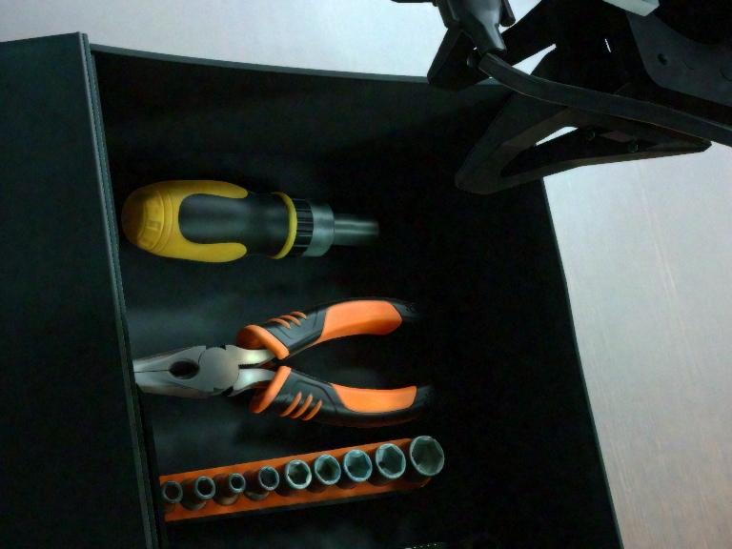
Which is nearer to us in this shot, the surface at [199, 192] or the surface at [147, 462]?
The surface at [147, 462], I think.
Calculate the distance from the steel socket at [383, 473] to the surface at [50, 516].
Estimated: 155 millimetres.
If I'm looking through this camera, how far away is the steel socket at [383, 473]?
Roughly 665 millimetres.
